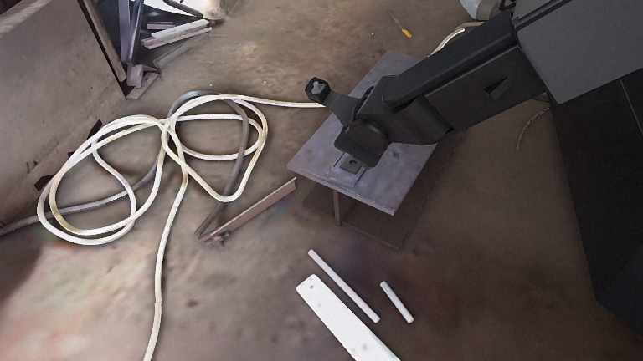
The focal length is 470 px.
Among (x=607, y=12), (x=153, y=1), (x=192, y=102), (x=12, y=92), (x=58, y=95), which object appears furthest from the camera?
(x=153, y=1)

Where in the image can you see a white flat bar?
(364, 339)

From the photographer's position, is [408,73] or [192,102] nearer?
[408,73]

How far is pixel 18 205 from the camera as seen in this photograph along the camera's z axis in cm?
86.0

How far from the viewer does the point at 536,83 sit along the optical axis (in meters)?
0.434

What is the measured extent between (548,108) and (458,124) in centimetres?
60.2

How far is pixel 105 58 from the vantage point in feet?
3.427

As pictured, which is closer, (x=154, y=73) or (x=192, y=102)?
(x=192, y=102)

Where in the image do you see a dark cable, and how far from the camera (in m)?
(234,104), 1.036 m

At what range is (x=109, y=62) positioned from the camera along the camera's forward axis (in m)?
1.056

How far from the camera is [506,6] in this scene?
3.938 ft

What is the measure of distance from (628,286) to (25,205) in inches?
38.95

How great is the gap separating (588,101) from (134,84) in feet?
3.133

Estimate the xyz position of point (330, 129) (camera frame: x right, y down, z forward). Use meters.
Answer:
(0.016, -0.090, 0.828)

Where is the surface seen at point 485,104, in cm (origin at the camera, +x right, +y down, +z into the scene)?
(16.3, -7.5, 46.3)

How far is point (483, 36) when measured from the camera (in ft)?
1.430

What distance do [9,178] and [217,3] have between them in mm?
717

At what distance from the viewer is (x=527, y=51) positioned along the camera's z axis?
38.4 centimetres

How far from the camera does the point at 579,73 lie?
1.240 ft
